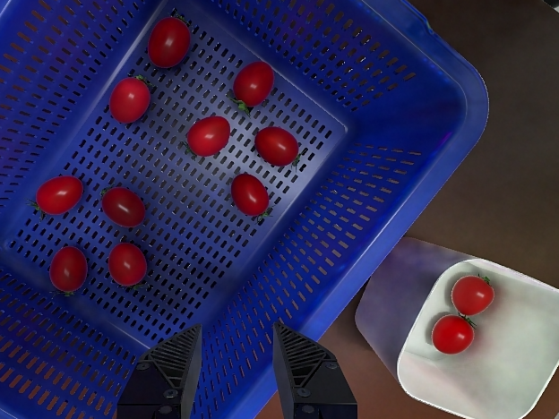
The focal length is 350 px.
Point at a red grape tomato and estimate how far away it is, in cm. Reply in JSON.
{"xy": [133, 270], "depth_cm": 28.7}
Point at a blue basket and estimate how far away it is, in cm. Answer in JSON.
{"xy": [428, 121], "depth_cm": 22.8}
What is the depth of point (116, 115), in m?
0.28
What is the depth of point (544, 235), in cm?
34.1
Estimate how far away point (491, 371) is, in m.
0.30
